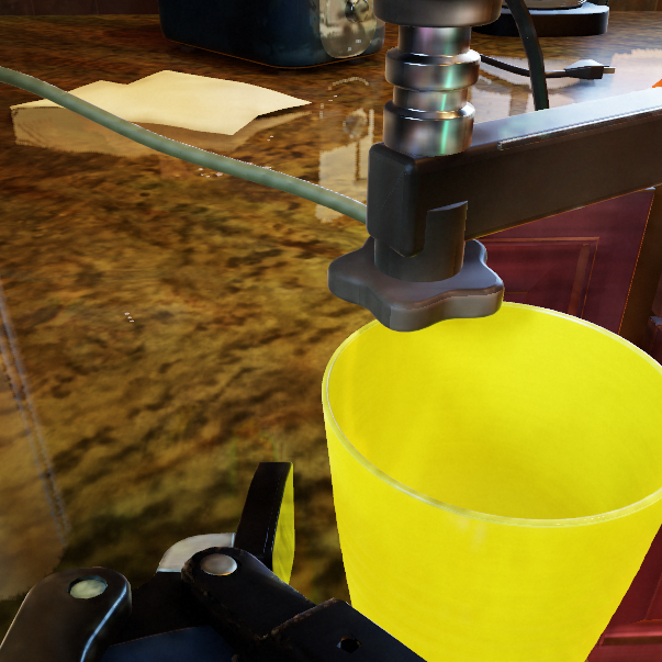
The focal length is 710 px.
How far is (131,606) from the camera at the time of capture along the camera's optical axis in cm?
10.3

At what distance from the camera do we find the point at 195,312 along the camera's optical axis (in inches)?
13.53

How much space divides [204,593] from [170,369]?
0.209 m

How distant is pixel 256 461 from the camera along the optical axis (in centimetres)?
25.5

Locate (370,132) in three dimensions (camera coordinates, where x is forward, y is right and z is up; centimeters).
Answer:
(59.2, 3.3, 16.4)

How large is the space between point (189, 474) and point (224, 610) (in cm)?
15.6

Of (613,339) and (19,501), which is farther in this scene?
(19,501)

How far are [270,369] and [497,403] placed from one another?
0.131 m

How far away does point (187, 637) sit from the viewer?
10.2cm

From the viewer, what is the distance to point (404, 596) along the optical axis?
5.62 inches

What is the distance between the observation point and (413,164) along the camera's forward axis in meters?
0.153

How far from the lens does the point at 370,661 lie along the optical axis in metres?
0.081

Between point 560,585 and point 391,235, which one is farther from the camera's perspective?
point 391,235

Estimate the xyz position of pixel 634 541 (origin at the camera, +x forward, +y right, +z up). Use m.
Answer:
(0.129, 0.055, -0.038)

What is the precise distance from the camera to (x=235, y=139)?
22.61 inches

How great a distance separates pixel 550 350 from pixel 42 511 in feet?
0.554

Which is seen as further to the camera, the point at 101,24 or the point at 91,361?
the point at 101,24
